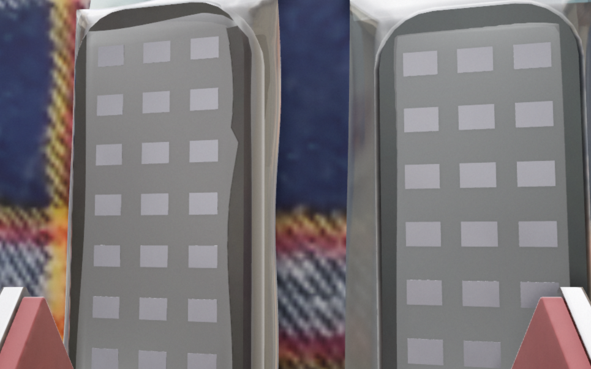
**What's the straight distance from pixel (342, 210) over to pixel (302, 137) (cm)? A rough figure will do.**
2 cm.

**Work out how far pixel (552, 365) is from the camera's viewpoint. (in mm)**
90 mm.

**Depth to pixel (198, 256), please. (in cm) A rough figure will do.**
14 cm.

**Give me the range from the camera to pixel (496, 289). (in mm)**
124 mm.

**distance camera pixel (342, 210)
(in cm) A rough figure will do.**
16 cm.

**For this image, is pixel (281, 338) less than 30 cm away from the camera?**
Yes.

